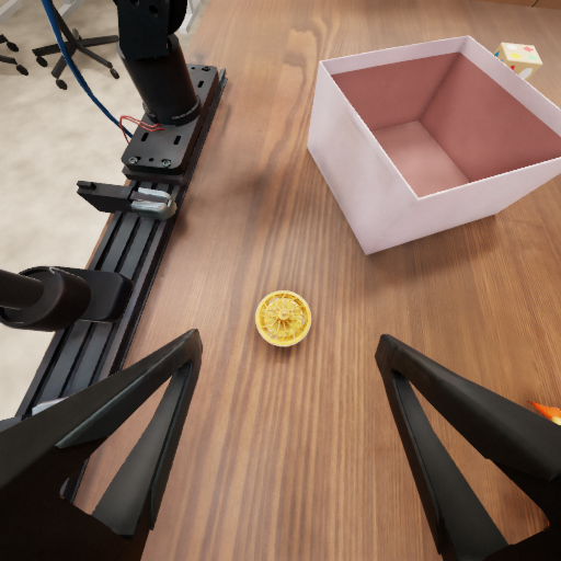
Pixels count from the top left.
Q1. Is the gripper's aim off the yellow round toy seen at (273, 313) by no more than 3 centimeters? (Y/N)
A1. N.

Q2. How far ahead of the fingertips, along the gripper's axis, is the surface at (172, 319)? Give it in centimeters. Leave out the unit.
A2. 8.7

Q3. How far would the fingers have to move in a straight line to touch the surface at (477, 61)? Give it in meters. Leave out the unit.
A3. 0.384

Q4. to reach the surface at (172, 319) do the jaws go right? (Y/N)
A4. N.

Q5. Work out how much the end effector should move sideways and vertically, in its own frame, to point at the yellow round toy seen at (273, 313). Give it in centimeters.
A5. 1.5 left, then 4.4 down

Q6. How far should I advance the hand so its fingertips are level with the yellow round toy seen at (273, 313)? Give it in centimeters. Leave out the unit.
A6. 7.8

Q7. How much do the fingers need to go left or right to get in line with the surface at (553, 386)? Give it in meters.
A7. 0.253 right

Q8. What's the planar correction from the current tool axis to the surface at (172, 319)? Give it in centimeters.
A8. 11.8 left, then 6.1 down

